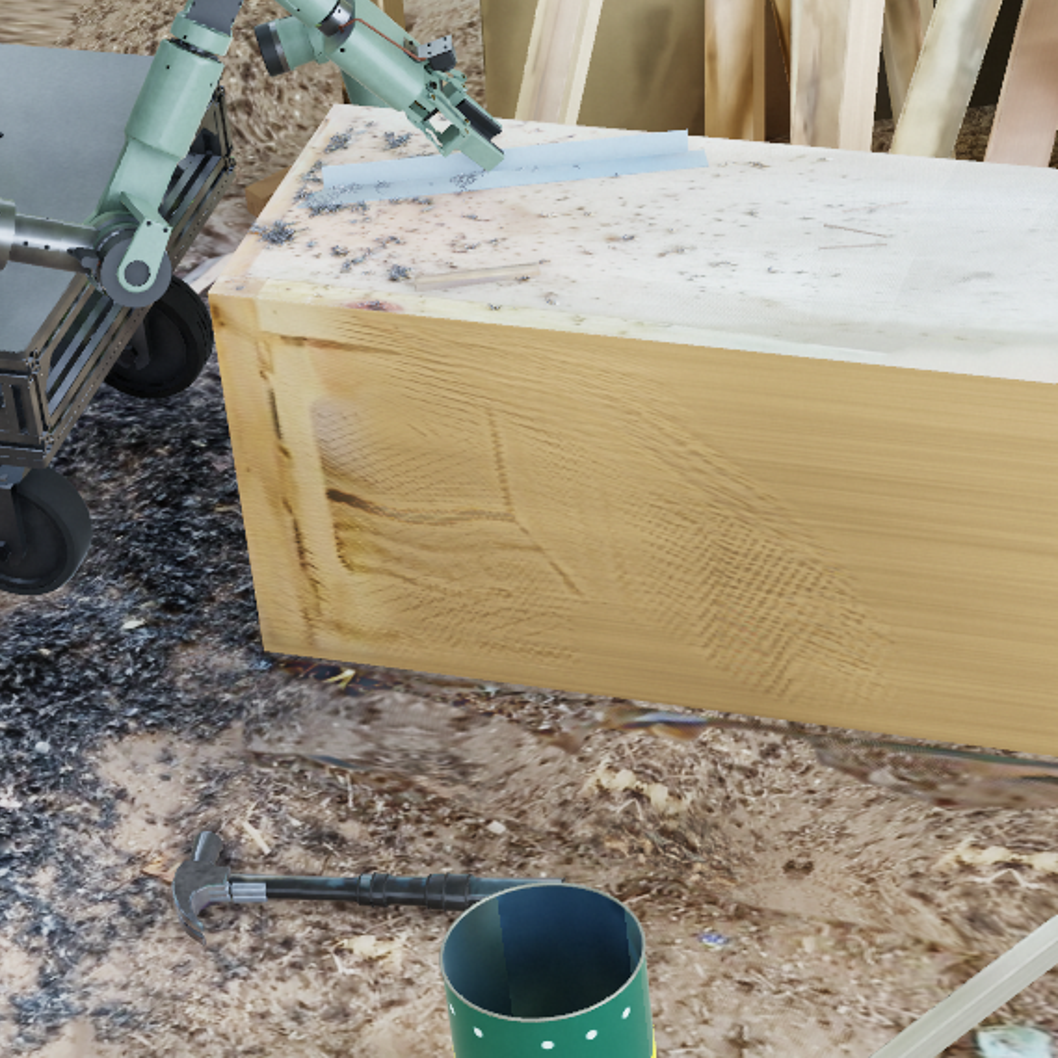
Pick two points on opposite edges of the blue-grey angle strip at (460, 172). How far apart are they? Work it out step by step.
True size ≈ 34.9 cm
Edges: (323, 186), (687, 149)
Size in the image = √((687 - 323)² + (186 - 149)²) = 366 px
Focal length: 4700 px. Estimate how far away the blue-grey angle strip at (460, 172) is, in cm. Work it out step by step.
Distance from the camera = focal length · true size / size in the image = 4700 · 34.9 / 366 = 448.2 cm
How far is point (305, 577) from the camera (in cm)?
453.2
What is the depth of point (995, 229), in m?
4.310
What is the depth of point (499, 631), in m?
4.484
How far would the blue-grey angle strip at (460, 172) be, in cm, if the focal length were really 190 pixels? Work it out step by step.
Distance from the camera = focal length · true size / size in the image = 190 · 34.9 / 366 = 18.1 cm
